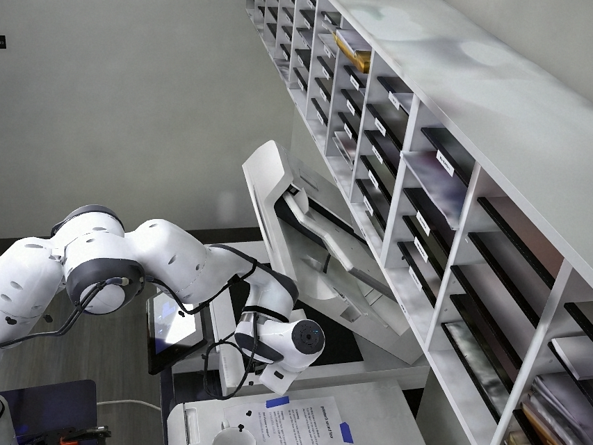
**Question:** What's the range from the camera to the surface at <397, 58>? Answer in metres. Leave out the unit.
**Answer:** 1.28

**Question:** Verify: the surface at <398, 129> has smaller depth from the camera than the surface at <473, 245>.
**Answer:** No

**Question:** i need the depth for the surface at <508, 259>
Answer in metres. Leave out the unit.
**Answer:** 0.98

